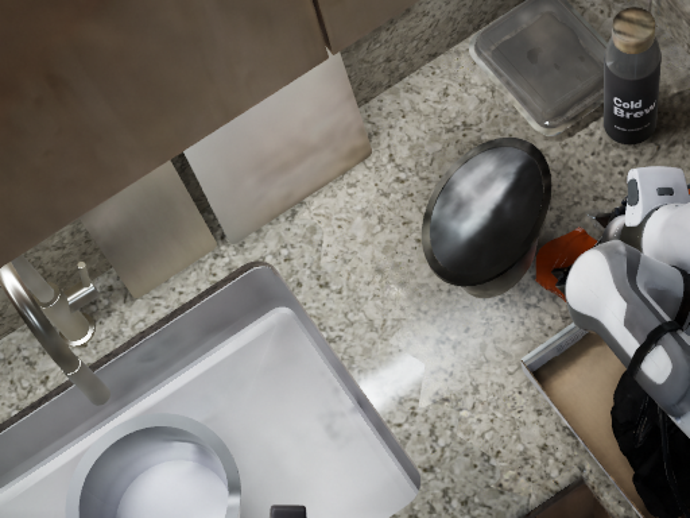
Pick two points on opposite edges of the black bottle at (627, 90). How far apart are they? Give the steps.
True span ≈ 6.9 cm
Opposite edges: (603, 90), (658, 90)
Apparent span = 658 − 603 = 55 px
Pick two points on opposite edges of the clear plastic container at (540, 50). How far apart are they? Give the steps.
True span ≈ 17.8 cm
Opposite edges: (508, 13), (590, 106)
Apparent span = √((590 − 508)² + (106 − 13)²) = 124 px
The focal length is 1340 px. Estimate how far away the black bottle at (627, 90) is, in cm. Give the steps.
Depth = focal length × true span / apparent span = 1340 × 6.9 / 55 = 168.1 cm
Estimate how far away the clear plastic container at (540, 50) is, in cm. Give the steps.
Depth = focal length × true span / apparent span = 1340 × 17.8 / 124 = 192.4 cm
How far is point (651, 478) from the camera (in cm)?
158.2
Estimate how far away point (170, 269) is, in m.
1.829
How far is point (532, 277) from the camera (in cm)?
175.4
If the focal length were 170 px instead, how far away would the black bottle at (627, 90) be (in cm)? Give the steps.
Depth = focal length × true span / apparent span = 170 × 6.9 / 55 = 21.3 cm
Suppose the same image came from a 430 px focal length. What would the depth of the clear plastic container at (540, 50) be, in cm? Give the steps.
Depth = focal length × true span / apparent span = 430 × 17.8 / 124 = 61.7 cm
